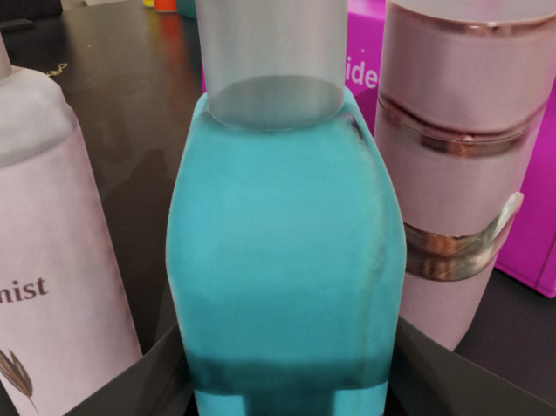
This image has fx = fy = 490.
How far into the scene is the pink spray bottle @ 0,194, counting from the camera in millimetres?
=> 124 millimeters from the camera.
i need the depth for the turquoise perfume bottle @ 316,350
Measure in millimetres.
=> 69 millimeters from the camera.
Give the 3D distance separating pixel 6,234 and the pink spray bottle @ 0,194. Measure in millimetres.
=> Around 12 millimeters.
